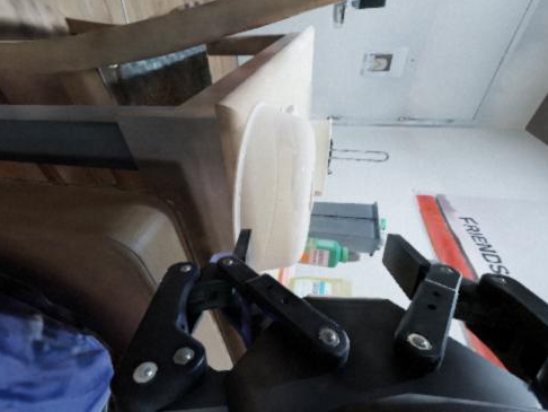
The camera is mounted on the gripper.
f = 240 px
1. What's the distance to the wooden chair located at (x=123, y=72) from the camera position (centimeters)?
That's 44.7 cm.
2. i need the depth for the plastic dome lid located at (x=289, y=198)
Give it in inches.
It's 8.3 in away.
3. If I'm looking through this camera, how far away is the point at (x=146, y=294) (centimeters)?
It's 24.5 cm away.
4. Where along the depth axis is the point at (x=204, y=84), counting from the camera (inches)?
The point at (x=204, y=84) sits about 29.0 in away.
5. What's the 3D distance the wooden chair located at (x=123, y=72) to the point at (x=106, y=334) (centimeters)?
Just about 45.7 cm.
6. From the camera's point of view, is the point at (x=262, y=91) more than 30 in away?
No.
